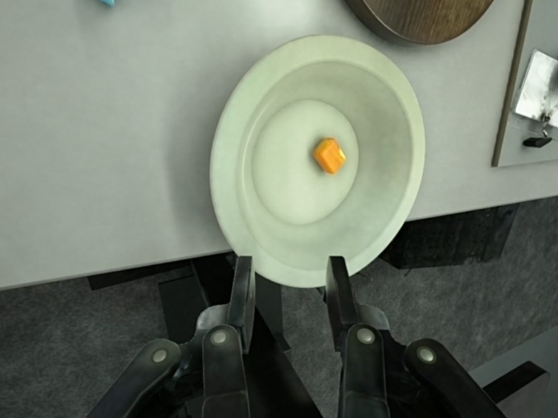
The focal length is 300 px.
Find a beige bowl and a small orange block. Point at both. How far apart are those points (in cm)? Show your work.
Beige bowl: at (288, 118), depth: about 20.5 cm
Small orange block: at (333, 153), depth: about 21.3 cm
Difference in the image plane: about 3.8 cm
Depth difference = 21.3 - 20.5 = 0.8 cm
Straight-line distance = sqrt(difference in the image plane^2 + depth difference^2) = sqrt(3.8^2 + 0.8^2) = 3.9 cm
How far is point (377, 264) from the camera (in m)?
1.366
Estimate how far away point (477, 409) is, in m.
0.085
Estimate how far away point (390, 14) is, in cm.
19.9
